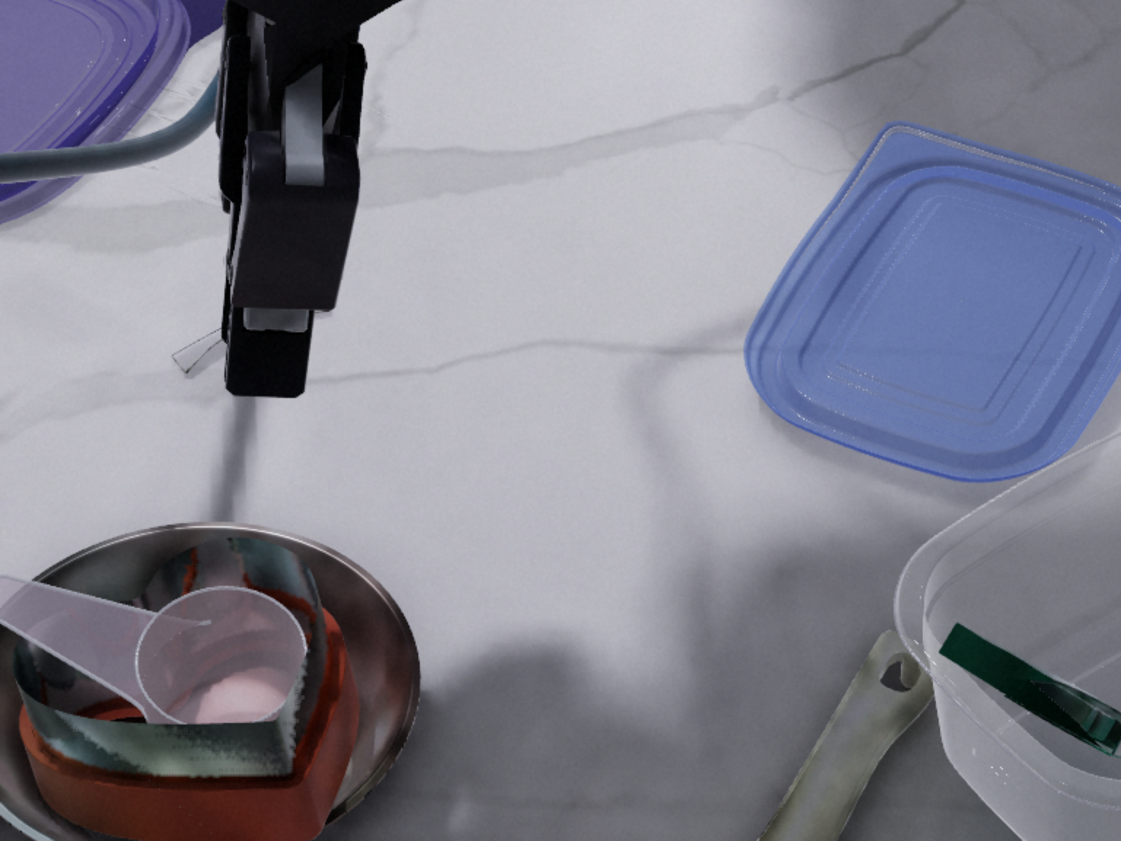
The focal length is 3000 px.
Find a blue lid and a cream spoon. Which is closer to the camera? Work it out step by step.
Blue lid: pixel (911, 357), depth ≈ 100.6 cm
Cream spoon: pixel (869, 717), depth ≈ 87.6 cm
Depths: 87.6 < 100.6
Answer: cream spoon
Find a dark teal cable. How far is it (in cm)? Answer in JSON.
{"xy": [168, 143], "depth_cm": 95.5}
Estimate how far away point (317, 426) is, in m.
0.988
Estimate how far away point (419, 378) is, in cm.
100.6
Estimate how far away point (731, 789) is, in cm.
88.0
